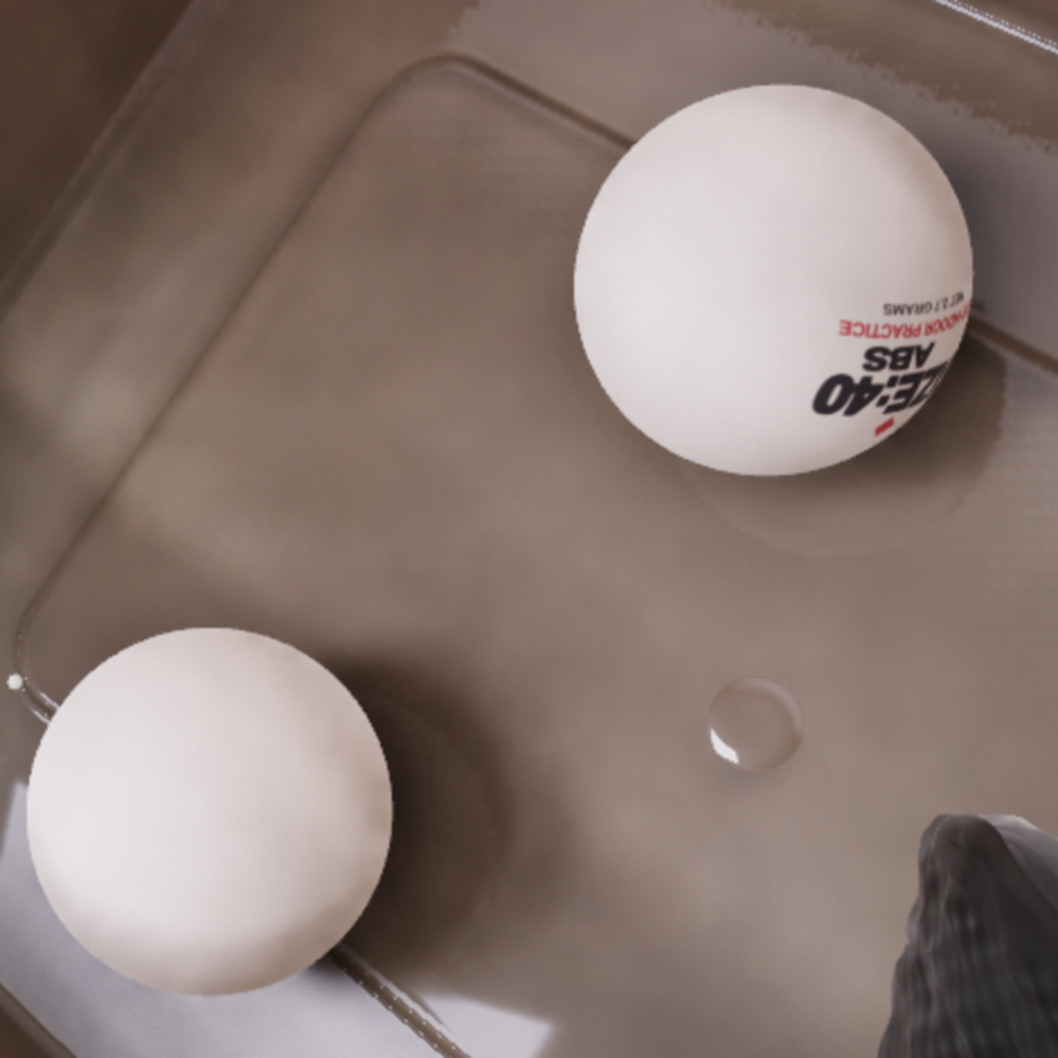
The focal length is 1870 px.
The width across the white table tennis ball at 138,791 works out to 1.5 inches.
